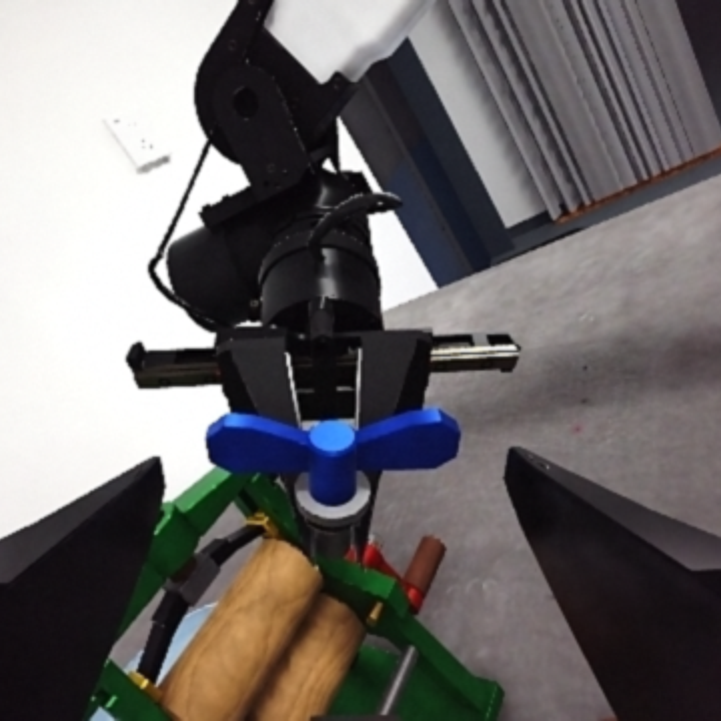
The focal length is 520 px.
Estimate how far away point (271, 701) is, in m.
0.25
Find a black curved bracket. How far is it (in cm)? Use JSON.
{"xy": [175, 595], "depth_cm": 23.2}
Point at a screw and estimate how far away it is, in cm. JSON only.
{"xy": [267, 447], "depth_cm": 14.8}
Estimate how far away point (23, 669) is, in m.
0.08
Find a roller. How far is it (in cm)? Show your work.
Pixel: (235, 643)
Endpoints: (210, 614), (276, 662)
Size in the image = sqrt((276 - 210)^2 + (662 - 614)^2) = 82 px
Physical size ≈ 3.8 cm
Distance from the camera = focal length * physical size / size in the image = 520 * 3.8 / 82 = 24.1 cm
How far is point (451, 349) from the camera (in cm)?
22.4
